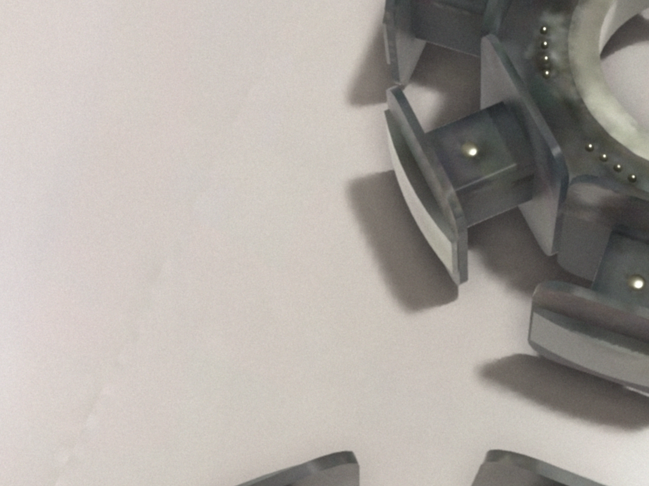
Going straight from the surface at (x=472, y=18) to the surface at (x=586, y=42) covers 15 millimeters.
Of the surface at (x=403, y=57) and the surface at (x=546, y=145), the camera is closer to the surface at (x=546, y=145).
The photo places the surface at (x=472, y=18) at a depth of 162 millimeters.
The surface at (x=572, y=193) lies at roughly 144 millimeters from the camera.
The Euclidean distance from the surface at (x=403, y=57) to the surface at (x=572, y=193) measures 38 millimeters.
As far as I can tell, the surface at (x=586, y=42) is 157 millimeters from the camera.
Relative to the camera, the surface at (x=418, y=151) sits at a depth of 148 millimeters.
